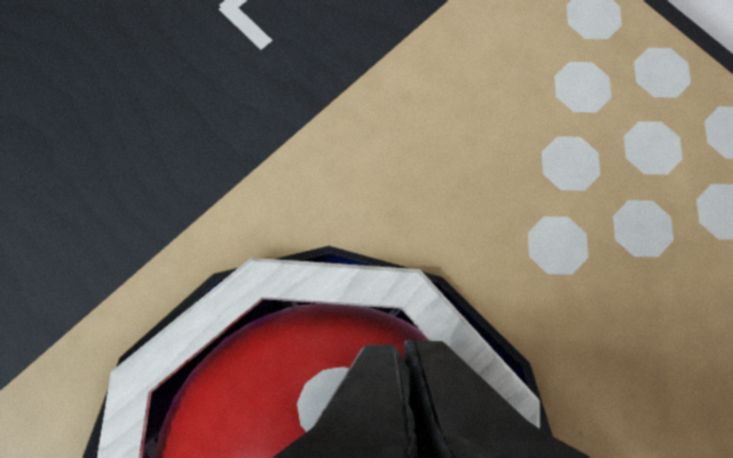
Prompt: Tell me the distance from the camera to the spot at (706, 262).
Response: 0.127 m

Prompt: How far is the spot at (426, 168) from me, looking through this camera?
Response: 0.131 m

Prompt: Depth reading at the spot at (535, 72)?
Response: 0.137 m

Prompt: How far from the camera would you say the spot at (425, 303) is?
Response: 0.117 m

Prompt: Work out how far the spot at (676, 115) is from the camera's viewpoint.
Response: 0.135 m

